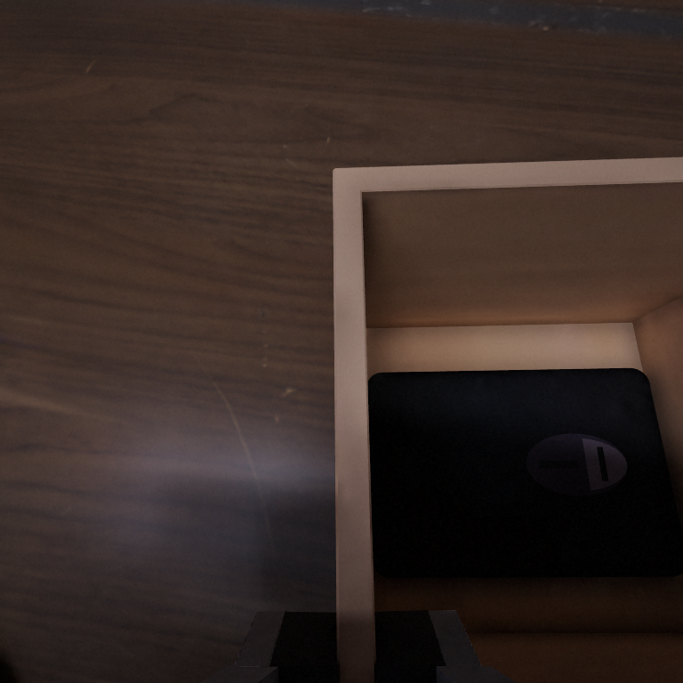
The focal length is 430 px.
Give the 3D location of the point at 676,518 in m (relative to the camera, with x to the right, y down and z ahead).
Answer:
(0.107, 0.057, 0.138)

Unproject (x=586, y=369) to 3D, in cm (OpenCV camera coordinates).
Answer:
(8.7, 1.0, 15.3)

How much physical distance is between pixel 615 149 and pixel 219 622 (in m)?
0.273

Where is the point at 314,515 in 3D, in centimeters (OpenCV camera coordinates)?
(-1.1, 6.8, 17.0)

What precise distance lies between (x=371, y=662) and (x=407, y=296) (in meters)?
0.095

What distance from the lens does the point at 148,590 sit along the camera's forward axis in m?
0.165

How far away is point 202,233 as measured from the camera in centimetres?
20.7

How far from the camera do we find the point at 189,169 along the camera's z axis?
0.217 m

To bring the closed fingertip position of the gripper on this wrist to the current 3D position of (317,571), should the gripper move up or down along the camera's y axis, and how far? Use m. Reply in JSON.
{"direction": "down", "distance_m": 0.032}

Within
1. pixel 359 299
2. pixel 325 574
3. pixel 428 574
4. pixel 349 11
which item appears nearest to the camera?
pixel 359 299

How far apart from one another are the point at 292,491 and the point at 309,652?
112 mm

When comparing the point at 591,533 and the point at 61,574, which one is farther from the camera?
the point at 61,574

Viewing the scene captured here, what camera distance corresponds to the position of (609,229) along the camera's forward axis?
0.097 m

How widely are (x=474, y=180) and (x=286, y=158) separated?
0.157m

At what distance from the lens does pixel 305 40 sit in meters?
0.238

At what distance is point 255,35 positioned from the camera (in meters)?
0.240

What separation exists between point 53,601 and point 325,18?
308mm

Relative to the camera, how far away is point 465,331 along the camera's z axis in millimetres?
162

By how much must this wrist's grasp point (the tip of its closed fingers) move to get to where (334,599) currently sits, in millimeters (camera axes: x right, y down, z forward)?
(-5, 41, 84)

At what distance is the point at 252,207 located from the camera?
21.0 cm

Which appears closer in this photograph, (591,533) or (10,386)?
(591,533)

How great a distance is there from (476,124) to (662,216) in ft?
0.495

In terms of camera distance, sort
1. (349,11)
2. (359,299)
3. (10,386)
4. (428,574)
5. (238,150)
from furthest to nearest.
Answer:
(349,11) > (238,150) > (10,386) > (428,574) > (359,299)

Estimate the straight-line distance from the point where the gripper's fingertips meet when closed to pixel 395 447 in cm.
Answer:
7.3

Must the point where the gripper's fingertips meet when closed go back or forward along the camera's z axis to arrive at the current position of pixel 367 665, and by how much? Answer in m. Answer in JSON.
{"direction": "back", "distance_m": 0.017}

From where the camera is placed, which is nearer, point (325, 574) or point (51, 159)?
point (325, 574)

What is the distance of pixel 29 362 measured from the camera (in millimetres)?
192
